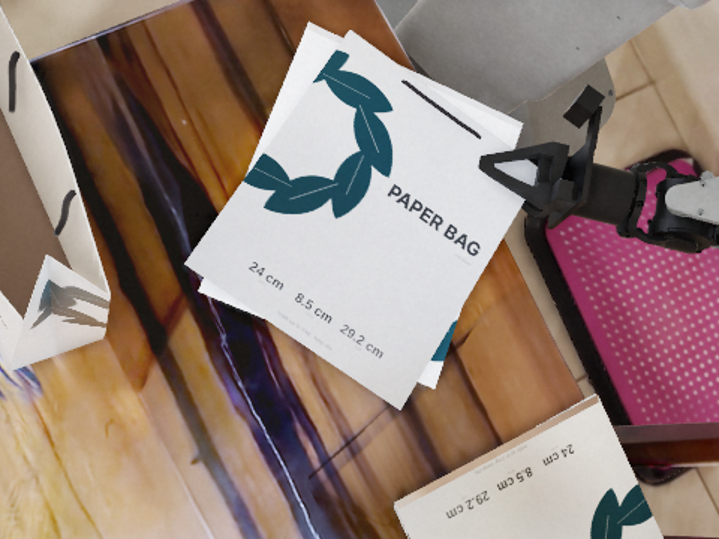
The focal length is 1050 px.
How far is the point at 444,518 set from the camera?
0.983 metres

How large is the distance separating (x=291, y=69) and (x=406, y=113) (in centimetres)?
12.1

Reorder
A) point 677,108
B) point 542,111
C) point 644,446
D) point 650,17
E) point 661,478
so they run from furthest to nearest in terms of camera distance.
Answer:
point 677,108 > point 661,478 > point 542,111 > point 644,446 > point 650,17

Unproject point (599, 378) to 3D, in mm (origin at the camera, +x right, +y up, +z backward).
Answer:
(449, -203, -1971)

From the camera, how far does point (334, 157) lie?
101.3 centimetres

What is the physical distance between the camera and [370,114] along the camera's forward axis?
1032mm

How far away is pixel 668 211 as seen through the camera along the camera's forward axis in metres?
1.060

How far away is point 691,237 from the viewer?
105.7 centimetres

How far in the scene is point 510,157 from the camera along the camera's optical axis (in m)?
1.054

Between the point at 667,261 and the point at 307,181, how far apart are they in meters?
1.238

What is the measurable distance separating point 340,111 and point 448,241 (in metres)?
0.165

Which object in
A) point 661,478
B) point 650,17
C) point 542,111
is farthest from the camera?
point 661,478

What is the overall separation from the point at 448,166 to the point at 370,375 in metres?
0.224

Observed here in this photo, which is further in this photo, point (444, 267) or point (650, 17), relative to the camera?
point (444, 267)

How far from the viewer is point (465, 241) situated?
103.4 cm

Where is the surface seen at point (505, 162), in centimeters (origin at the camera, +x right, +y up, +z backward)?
(14.7, 10.8, -106.4)

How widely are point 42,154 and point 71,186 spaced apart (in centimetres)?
10.8

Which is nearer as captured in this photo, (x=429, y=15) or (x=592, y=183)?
(x=592, y=183)

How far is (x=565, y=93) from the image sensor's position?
62.77 inches

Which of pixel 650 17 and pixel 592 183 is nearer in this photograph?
pixel 650 17

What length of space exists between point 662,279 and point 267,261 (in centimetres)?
126.3

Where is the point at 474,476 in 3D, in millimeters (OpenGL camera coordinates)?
(109, -197, -1000)

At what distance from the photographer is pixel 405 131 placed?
1039 millimetres
